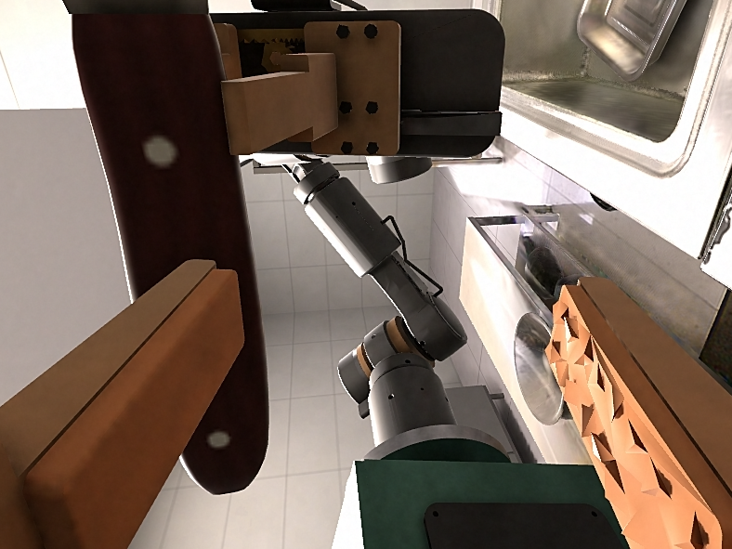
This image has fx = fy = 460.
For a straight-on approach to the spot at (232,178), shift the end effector 3.3cm to the left and 1.0cm up.
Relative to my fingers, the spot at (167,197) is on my left.
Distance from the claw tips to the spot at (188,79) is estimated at 5.5cm.
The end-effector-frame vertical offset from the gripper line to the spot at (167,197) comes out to 0.8cm up.
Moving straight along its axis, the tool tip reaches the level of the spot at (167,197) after 2.7cm.
